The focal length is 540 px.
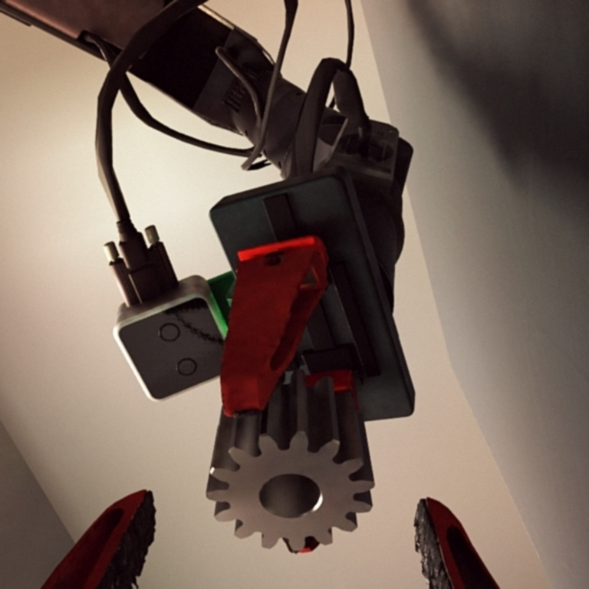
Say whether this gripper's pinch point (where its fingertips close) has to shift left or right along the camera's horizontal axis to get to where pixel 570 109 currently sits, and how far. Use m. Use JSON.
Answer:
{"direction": "right", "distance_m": 0.131}

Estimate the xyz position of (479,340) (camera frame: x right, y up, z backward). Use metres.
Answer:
(0.244, -0.060, -0.711)

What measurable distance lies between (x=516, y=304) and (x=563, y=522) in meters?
0.230

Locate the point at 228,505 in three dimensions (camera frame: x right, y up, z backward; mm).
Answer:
(-17, -54, -138)

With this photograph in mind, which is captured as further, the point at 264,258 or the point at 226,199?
the point at 226,199

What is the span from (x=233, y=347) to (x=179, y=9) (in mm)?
130

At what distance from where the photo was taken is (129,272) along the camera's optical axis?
0.726 ft

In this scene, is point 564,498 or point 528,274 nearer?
point 528,274

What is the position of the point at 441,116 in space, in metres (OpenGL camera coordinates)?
(0.150, 0.181, -0.549)

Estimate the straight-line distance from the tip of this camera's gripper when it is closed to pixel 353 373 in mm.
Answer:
87

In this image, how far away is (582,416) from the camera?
364mm

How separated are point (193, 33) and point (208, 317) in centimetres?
34.8

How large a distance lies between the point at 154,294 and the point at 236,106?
0.295m

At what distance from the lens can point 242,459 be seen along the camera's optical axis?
12.9 cm

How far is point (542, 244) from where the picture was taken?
1.134 feet

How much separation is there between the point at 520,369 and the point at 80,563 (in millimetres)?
481

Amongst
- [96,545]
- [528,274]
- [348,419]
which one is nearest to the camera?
[96,545]

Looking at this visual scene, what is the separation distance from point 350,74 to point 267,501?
7.04 inches

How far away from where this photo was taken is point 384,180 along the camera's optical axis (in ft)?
0.848

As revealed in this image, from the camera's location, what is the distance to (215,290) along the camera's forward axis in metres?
0.246

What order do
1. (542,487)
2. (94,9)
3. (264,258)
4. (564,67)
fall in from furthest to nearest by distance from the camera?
(542,487) → (94,9) → (564,67) → (264,258)

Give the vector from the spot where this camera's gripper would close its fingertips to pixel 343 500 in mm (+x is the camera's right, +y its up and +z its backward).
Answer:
(15, 0, 1)

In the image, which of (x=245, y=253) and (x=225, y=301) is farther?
(x=225, y=301)

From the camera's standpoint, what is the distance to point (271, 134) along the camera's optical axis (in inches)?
16.43

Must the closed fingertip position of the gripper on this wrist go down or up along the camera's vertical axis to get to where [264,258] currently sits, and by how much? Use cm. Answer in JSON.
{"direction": "up", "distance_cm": 6.3}

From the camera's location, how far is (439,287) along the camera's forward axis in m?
1.006

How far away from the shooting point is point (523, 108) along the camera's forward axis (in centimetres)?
31.1
